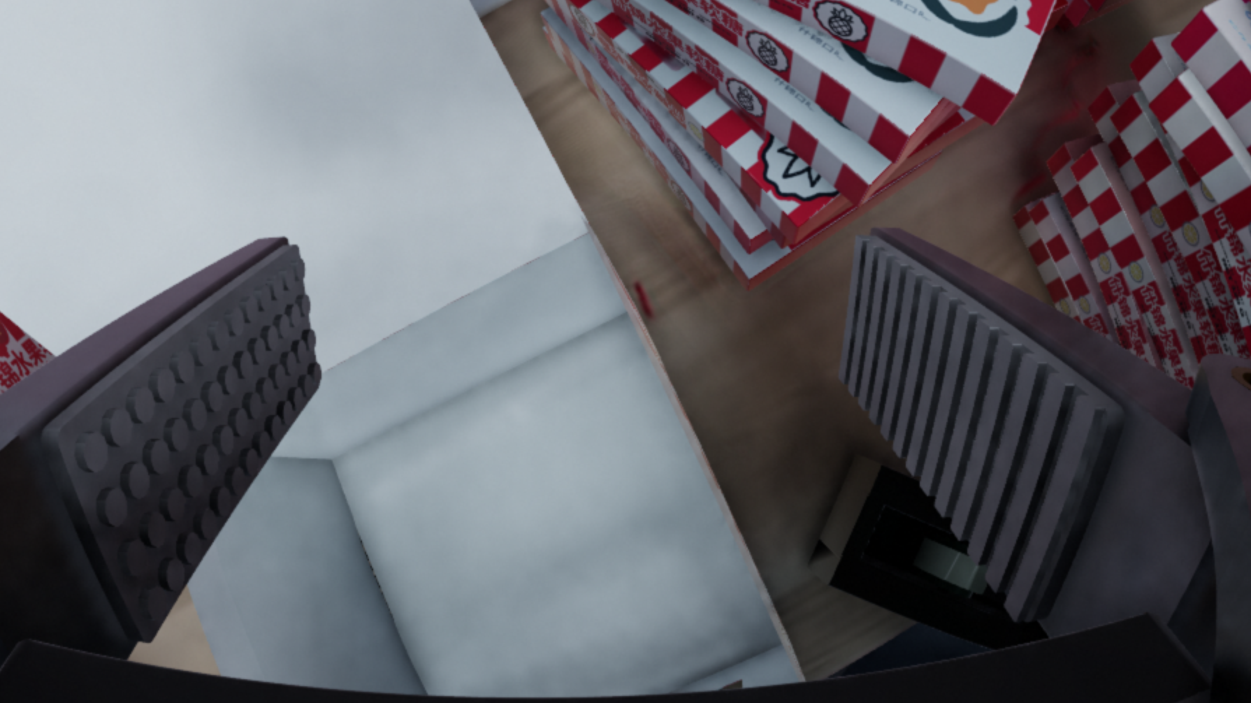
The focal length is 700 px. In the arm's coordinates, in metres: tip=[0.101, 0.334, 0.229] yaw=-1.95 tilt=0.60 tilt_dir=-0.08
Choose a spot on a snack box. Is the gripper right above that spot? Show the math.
Snack box: at (758, 84)
Where the gripper would land: (681, 417)
Offset right in the picture ≈ 0.042 m
Offset up in the picture ≈ 0.108 m
Picture right, in the arm's axes = (cos(yaw), sin(yaw)) = (cos(-1.95), sin(-1.95)) = (-0.370, -0.929)
Picture up, in the arm's axes = (-sin(yaw), cos(yaw)) = (0.929, -0.370)
Move = offset right × picture right + offset up × picture up = 0.042 × (-0.370, -0.929) + 0.108 × (0.929, -0.370) = (0.085, -0.079) m
New position = tip + move = (0.101, 0.334) + (0.085, -0.079) = (0.186, 0.255) m
Length of the move = √(0.085² + (-0.079)²) = 0.116 m
Lined up (within 0.02 m)? 0.116 ≥ 0.02, so no
